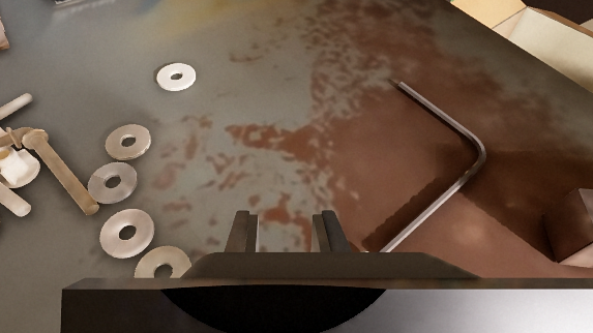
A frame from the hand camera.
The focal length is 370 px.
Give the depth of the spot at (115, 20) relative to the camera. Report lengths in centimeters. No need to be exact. 32 centimeters
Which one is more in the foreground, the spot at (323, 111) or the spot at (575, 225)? the spot at (575, 225)
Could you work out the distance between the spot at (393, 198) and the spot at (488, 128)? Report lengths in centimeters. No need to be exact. 9 centimeters
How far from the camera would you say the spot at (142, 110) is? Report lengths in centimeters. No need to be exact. 25 centimeters
